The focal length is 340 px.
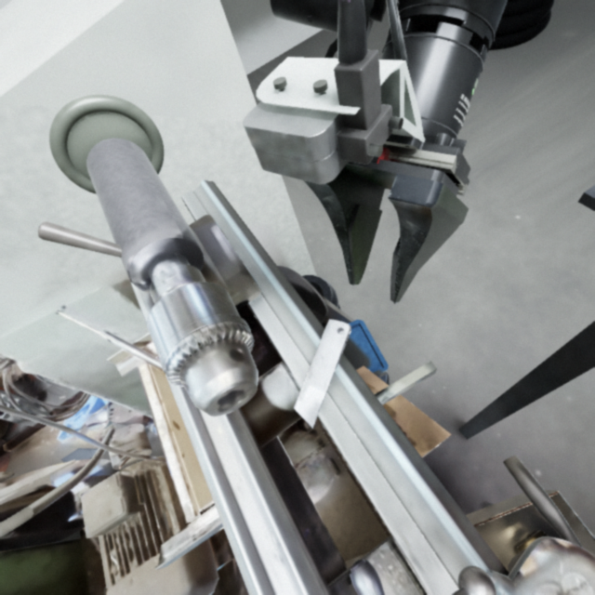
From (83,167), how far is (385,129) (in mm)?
307

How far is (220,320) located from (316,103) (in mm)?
110

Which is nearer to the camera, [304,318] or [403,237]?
[403,237]

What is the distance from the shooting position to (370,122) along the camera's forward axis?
0.406ft

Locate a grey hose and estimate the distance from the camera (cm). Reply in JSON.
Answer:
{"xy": [26, 513], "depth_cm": 50.0}

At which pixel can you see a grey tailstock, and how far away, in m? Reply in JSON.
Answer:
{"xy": [142, 207], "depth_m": 0.230}

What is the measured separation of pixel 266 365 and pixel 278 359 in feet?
0.065

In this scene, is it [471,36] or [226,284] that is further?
[226,284]

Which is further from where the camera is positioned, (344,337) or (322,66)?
(344,337)

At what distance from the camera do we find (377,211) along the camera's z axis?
26.2 centimetres

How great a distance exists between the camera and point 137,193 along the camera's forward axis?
0.240 meters

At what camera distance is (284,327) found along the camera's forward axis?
32.2 cm

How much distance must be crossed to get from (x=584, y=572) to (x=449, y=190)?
223 millimetres

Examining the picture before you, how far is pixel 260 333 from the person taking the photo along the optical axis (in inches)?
17.49

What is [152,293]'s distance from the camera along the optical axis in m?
0.208

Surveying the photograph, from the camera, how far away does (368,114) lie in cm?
12.1

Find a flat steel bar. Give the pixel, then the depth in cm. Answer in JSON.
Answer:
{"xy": [329, 353], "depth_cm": 28.9}

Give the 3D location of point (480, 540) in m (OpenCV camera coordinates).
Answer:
(0.118, 0.157, 0.217)

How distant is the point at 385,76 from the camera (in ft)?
0.408

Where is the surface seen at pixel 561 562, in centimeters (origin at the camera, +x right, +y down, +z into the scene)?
(14.9, 15.0, 18.9)
